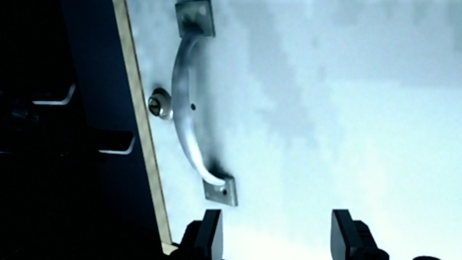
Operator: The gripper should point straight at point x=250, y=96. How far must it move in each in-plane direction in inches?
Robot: 0.6 to the left, then 1.5 up
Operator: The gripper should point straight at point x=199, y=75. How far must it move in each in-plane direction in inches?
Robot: 1.9 to the left, then 1.9 up
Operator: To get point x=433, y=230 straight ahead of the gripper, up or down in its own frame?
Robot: down
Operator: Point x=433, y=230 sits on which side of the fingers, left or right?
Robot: right
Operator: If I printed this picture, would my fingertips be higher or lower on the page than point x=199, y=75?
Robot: Lower.
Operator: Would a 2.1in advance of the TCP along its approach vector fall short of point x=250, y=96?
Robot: Yes.
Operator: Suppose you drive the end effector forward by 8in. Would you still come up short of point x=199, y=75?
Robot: No.
